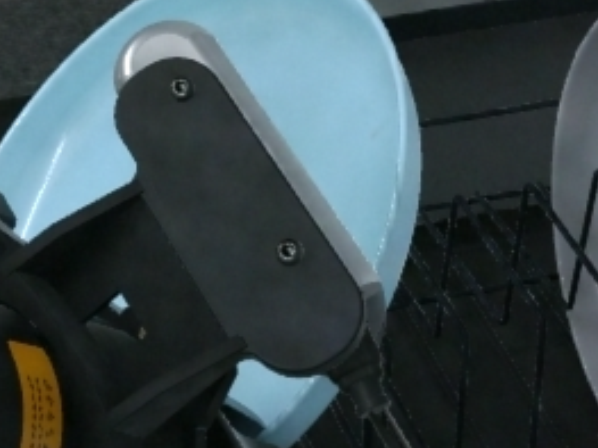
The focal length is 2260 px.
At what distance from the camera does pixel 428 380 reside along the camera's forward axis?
90.8 cm

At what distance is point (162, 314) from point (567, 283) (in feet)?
1.495

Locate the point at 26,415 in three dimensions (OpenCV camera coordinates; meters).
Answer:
(-0.055, 0.038, 0.451)

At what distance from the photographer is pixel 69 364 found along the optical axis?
1.549 feet

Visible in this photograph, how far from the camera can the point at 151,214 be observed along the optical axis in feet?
1.582

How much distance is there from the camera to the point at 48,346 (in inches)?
18.74

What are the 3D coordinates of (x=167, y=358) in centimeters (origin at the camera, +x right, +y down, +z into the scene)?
(-2.8, 2.8, 47.4)

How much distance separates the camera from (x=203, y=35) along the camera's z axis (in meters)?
0.500

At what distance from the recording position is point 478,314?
943 millimetres

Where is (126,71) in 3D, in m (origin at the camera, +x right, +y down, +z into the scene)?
(-0.038, -0.034, 0.499)

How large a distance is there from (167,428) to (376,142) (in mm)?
162

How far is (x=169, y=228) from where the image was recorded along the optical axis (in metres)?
0.478

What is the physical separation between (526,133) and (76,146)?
0.394 meters

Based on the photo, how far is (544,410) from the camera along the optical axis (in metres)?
0.894

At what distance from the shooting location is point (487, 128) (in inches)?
42.55
